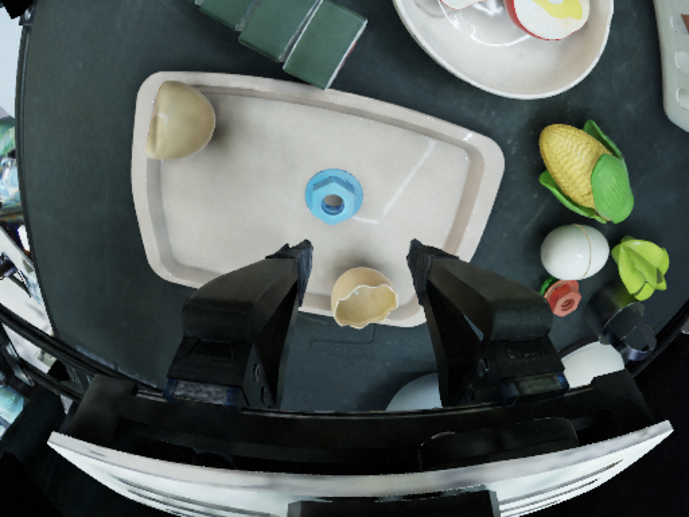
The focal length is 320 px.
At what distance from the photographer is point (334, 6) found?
0.330 feet

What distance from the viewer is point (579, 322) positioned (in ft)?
0.847

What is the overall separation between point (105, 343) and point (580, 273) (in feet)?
1.507

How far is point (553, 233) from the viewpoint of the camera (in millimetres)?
184

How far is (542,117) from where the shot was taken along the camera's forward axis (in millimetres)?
155

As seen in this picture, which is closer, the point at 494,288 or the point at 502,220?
the point at 494,288

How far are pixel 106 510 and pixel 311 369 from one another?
45.7 cm

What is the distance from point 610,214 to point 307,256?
180mm

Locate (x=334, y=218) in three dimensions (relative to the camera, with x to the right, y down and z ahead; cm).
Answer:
(-0.6, -2.3, 18.2)

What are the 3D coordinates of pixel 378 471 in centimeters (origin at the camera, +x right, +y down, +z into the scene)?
(0.9, 5.6, 7.2)

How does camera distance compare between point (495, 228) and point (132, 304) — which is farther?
point (132, 304)

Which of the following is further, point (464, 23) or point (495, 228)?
point (495, 228)

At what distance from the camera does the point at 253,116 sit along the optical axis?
0.526 ft

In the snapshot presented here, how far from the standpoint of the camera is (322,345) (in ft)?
0.889

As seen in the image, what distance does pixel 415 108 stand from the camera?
0.159 meters

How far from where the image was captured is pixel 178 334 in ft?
0.891

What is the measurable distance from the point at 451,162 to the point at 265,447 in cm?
17.0
